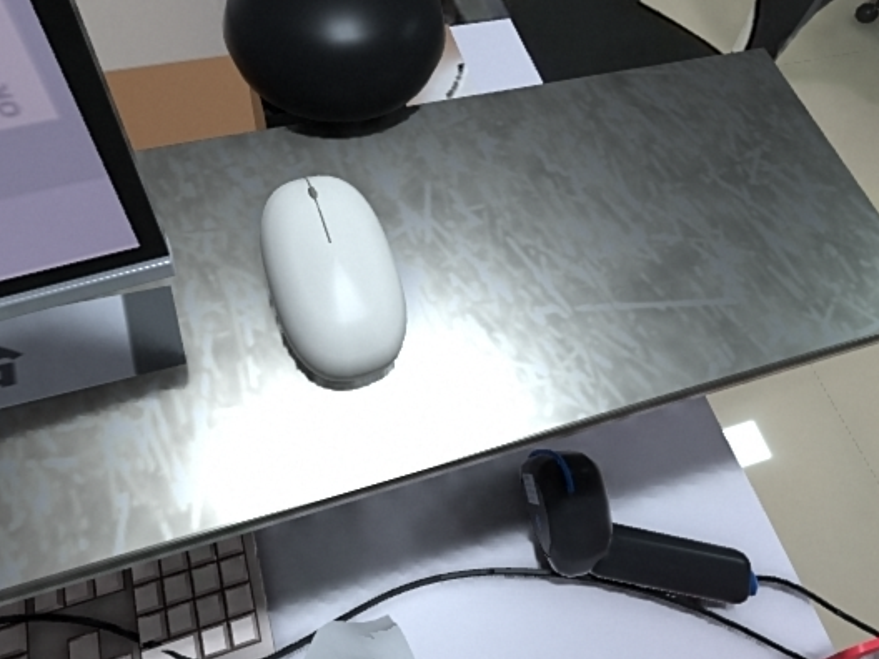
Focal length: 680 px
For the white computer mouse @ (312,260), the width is 6 centimeters.
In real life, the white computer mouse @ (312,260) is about 10 centimeters long.
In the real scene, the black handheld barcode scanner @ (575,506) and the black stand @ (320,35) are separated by 34 centimeters, point to point.
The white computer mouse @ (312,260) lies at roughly 30 centimeters from the camera.
